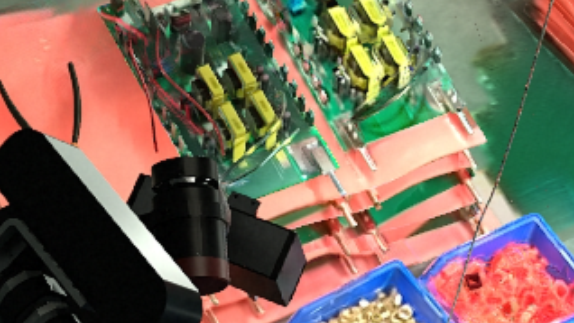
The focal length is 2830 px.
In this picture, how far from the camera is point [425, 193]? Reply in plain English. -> 2.66 meters from the camera.
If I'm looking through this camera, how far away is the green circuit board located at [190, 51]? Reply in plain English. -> I'd estimate 2.60 meters.
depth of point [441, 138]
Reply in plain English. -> The camera is 2.61 meters from point [441, 138].
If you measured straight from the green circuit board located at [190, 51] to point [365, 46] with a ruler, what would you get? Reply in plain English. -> About 0.18 meters, straight-line.
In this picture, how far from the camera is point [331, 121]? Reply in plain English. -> Looks like 2.61 meters.
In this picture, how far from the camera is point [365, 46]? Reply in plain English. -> Somewhere near 2.66 meters.
